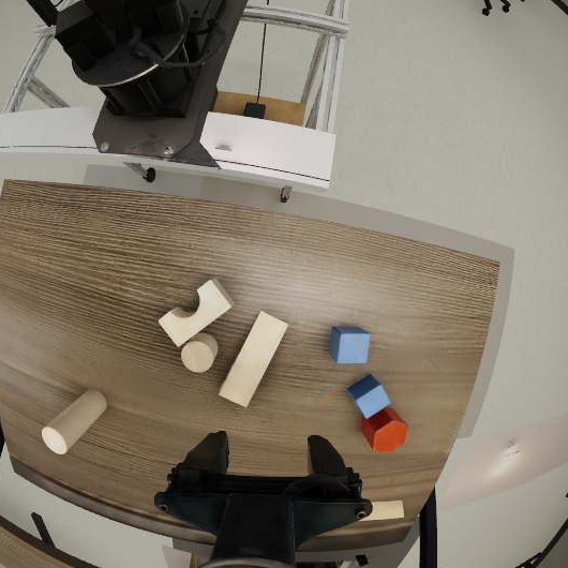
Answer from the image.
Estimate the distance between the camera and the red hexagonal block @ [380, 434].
0.251 meters
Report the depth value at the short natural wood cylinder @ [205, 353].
0.241 meters
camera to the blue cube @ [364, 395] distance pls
0.258 meters
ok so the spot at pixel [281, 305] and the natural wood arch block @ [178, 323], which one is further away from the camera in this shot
the spot at pixel [281, 305]
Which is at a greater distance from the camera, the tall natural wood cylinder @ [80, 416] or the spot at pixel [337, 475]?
the tall natural wood cylinder @ [80, 416]
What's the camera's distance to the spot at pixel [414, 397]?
0.295 meters
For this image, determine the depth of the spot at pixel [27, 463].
0.261 meters
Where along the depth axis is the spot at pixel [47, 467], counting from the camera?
0.264 meters
